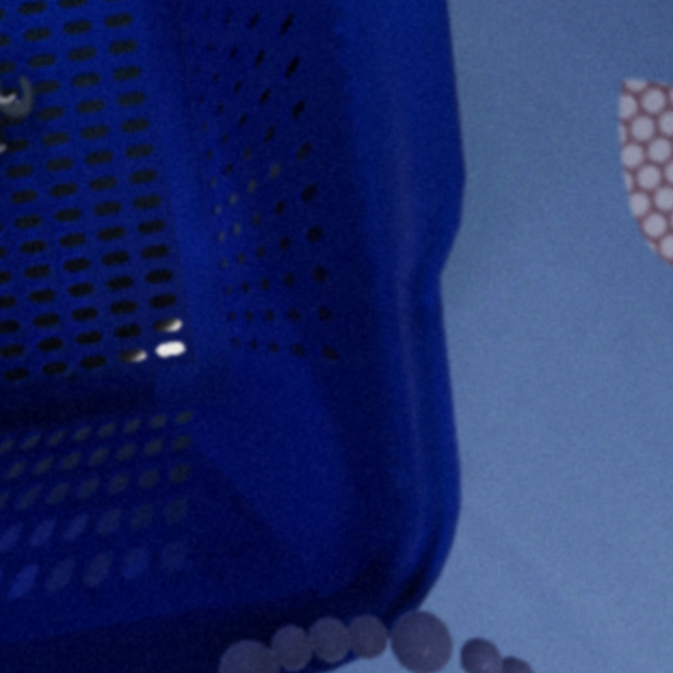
1. quick q: the spot at pixel (219, 381) farther from cam than the spot at pixel (368, 507)?
1: Yes
2: No
1: Yes
2. What depth does the camera see the spot at pixel (405, 72) at?
1: 8.6 in
2: 4.2 in
2: 4.2 in
3. For the spot at pixel (128, 617) and the spot at pixel (249, 100), whose distance to the camera is larger?
1: the spot at pixel (249, 100)
2: the spot at pixel (128, 617)
1: the spot at pixel (249, 100)
4. Where along the depth axis is the spot at pixel (397, 596), counting from the camera?
1: 4.5 in
2: 7.8 in
3: 13.5 in
1: 4.5 in
5. Estimate the camera's range to the spot at pixel (301, 141).
1: 18.3 in
2: 9.6 in
3: 5.0 in
4: 34.9 in
3: 5.0 in
6. What is the Euclidean distance between the spot at pixel (368, 507) and the spot at pixel (128, 617)?
1: 3.6 in
2: 0.9 in
3: 1.8 in
3: 1.8 in
